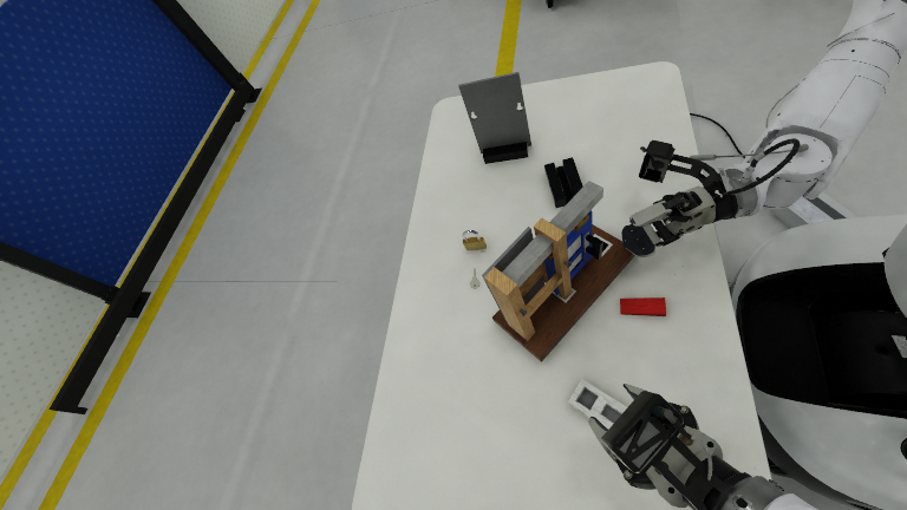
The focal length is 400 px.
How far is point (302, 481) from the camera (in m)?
1.30
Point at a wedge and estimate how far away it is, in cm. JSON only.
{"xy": [656, 303], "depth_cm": 64.5}
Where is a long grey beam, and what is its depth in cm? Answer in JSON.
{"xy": [586, 194], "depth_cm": 55.4}
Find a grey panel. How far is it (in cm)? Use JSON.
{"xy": [483, 99], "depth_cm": 79.5}
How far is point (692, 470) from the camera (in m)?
0.38
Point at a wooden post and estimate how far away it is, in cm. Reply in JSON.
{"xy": [552, 233], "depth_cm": 52.8}
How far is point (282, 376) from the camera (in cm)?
152.3
